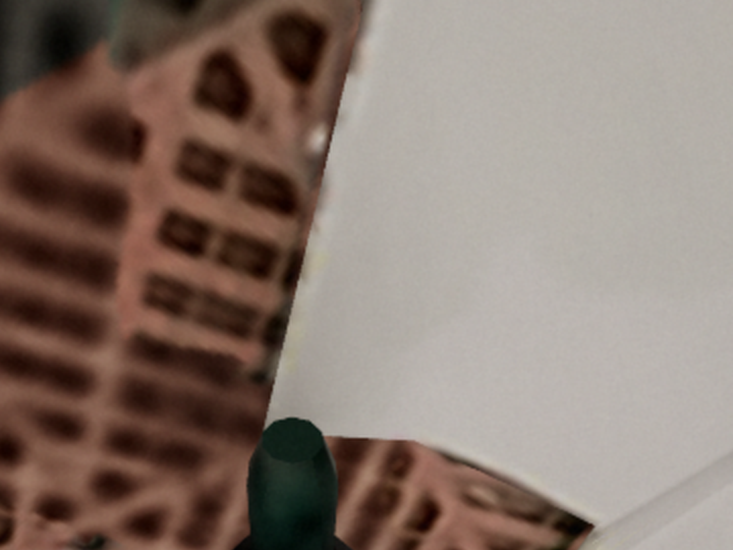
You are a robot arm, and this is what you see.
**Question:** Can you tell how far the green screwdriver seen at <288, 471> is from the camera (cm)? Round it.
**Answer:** 11 cm.

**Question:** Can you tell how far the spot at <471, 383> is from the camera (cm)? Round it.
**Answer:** 20 cm.

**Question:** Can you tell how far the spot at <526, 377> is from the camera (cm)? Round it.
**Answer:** 20 cm.

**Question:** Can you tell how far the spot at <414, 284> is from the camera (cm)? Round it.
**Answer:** 18 cm.

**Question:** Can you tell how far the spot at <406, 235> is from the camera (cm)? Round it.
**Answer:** 18 cm.

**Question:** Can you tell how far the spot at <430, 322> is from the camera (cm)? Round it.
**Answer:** 19 cm.

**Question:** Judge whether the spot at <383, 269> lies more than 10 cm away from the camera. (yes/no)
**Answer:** Yes.

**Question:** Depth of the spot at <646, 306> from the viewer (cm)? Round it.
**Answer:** 19 cm.

